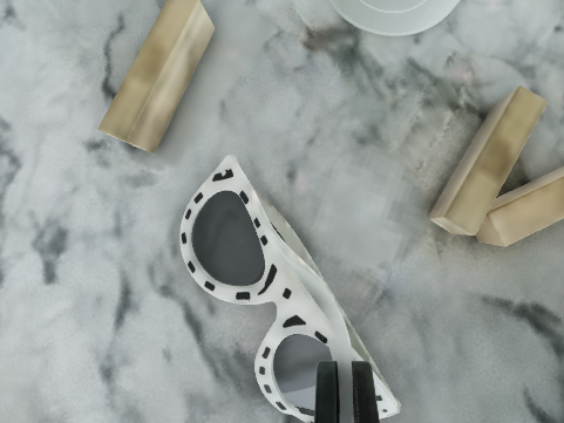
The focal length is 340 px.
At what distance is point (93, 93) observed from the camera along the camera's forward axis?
190mm

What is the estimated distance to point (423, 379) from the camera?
16.6cm

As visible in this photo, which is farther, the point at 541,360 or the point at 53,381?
the point at 53,381

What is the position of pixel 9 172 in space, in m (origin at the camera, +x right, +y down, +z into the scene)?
(-0.137, -0.023, 0.194)

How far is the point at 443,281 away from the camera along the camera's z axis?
165 millimetres

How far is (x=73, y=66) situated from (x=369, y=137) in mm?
166

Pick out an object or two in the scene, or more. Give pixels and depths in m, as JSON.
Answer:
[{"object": "wooden block", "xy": [156, 59], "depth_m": 0.159}]

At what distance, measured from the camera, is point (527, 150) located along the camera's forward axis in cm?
16.0

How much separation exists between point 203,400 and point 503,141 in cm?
18.4

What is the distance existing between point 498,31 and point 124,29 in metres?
0.209

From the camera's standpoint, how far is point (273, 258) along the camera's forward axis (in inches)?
5.09

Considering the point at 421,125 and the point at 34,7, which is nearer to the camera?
the point at 421,125

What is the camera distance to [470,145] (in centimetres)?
16.1

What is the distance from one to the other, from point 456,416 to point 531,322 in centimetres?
5.7

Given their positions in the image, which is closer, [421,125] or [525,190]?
[525,190]

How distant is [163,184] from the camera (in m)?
0.184

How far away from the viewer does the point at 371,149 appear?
0.560ft

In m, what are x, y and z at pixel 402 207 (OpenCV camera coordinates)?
(0.063, -0.003, 0.168)
